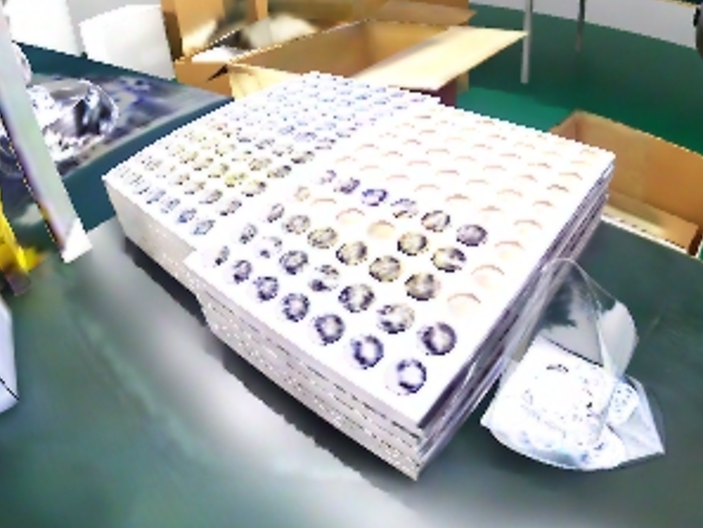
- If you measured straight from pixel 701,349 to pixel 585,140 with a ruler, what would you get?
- Roughly 91.9 centimetres.
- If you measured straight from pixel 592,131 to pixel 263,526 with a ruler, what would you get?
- Roughly 118.9 centimetres.
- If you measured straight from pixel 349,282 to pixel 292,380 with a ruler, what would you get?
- Roughly 9.8 centimetres.
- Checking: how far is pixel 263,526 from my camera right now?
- Roughly 33.4 centimetres.
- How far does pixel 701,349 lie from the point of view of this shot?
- Roughly 38.8 centimetres.
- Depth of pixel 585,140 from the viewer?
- Roughly 115.9 centimetres.
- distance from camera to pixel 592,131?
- Roughly 112.7 centimetres.
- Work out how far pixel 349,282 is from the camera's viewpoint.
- Roughly 37.8 centimetres.
